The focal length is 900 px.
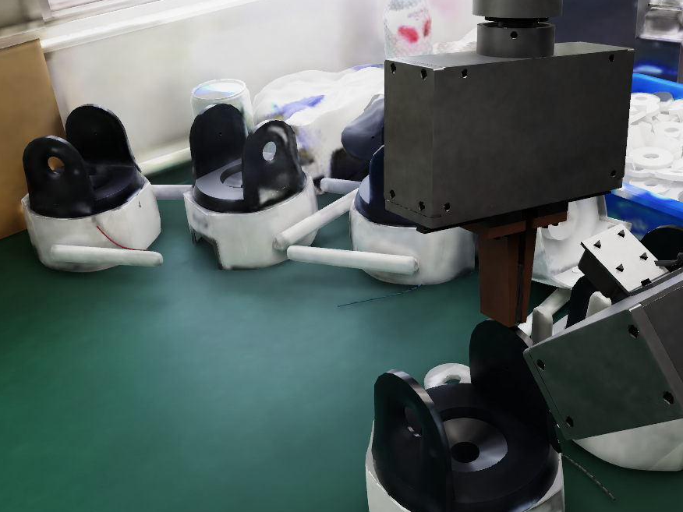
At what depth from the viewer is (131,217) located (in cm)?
88.9

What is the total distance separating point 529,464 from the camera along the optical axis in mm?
527

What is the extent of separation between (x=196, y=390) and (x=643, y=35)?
68.8 centimetres

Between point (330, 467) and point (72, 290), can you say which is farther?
point (72, 290)

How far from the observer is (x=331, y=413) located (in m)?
0.688

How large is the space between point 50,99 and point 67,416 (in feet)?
1.244

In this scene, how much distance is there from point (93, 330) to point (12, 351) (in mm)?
69

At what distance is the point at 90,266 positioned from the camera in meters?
0.892

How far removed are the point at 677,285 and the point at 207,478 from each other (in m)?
0.404

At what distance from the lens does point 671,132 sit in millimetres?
929

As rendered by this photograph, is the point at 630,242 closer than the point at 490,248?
Yes

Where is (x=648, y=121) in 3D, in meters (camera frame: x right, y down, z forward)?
(0.313, -0.136, 0.901)

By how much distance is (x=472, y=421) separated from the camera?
1.883 ft

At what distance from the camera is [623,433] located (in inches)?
23.59

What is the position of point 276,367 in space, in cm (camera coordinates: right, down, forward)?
(-5.3, 9.1, 74.1)

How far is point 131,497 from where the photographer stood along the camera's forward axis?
2.085ft

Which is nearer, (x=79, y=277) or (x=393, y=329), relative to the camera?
(x=393, y=329)

